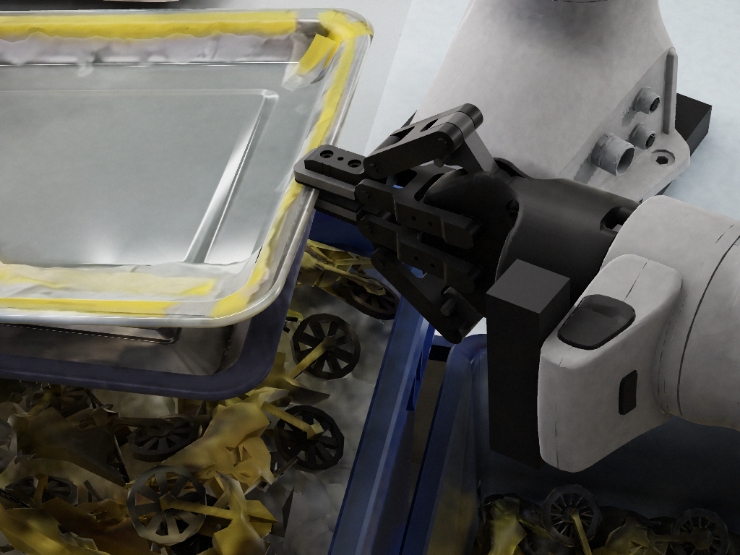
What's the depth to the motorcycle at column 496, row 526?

The camera is 45.6 inches from the motorcycle at column 496, row 526.

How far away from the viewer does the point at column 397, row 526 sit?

Depth: 46.4 inches.

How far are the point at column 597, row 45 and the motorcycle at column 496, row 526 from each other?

It's about 12.0 inches.

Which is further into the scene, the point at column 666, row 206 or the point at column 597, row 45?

I think the point at column 597, row 45.

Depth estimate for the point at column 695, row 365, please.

Roughly 29.9 inches from the viewpoint.

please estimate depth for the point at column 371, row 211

Depth: 34.5 inches.

